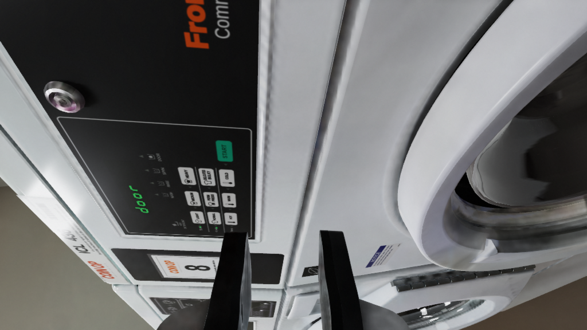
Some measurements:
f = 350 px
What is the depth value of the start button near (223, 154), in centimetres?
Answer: The camera is 25.7 centimeters from the start button near (223, 154).
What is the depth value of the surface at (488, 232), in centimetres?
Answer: The camera is 41.9 centimeters from the surface at (488, 232).
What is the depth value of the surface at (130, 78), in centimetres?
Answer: The camera is 20.1 centimeters from the surface at (130, 78).
